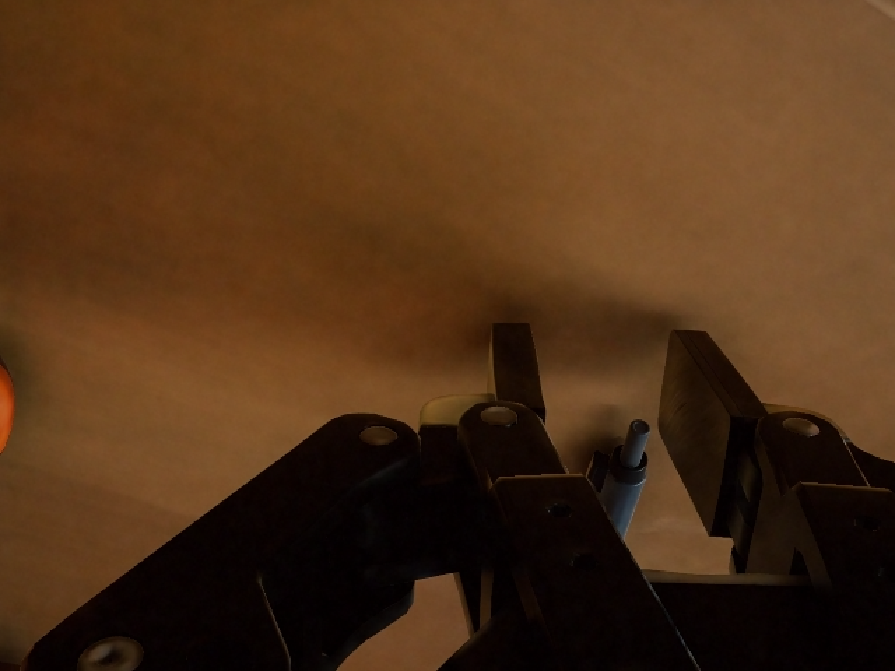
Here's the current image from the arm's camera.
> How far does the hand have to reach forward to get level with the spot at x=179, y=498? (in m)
0.025
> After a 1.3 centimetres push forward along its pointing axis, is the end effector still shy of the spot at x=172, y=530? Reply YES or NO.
YES
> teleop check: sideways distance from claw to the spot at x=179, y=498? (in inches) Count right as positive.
-3.5
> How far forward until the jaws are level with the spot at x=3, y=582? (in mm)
40
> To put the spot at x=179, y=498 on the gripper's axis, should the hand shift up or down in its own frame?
down
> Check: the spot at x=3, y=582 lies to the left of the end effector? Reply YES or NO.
YES
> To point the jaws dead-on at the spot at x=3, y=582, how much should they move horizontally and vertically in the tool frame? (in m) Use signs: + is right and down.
(-0.143, 0.076)
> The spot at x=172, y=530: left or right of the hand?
left
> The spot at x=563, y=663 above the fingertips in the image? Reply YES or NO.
NO
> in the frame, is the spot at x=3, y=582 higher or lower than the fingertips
lower
